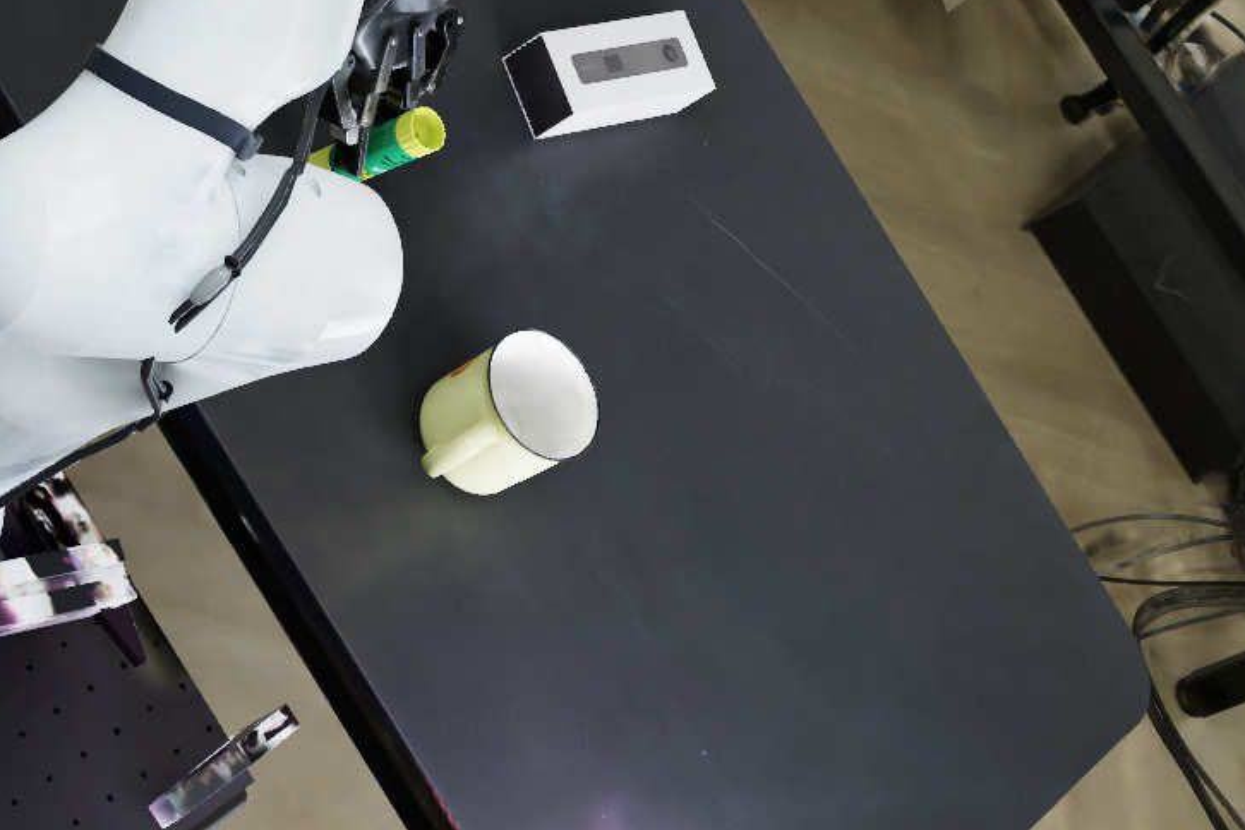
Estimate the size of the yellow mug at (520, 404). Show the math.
Real size: about 12.1 cm
Opposite edges: (424, 445), (589, 375)
Size in the image = sqrt((589 - 424)^2 + (445 - 375)^2) = 179 px
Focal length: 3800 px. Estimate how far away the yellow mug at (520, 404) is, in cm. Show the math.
Depth = focal length * real size / size in the image = 3800 * 12.1 / 179 = 256.9 cm
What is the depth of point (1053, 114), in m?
4.34
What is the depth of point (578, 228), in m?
2.73
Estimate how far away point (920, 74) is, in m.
4.22
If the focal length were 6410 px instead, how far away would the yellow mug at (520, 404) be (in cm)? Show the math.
Depth = focal length * real size / size in the image = 6410 * 12.1 / 179 = 433.3 cm
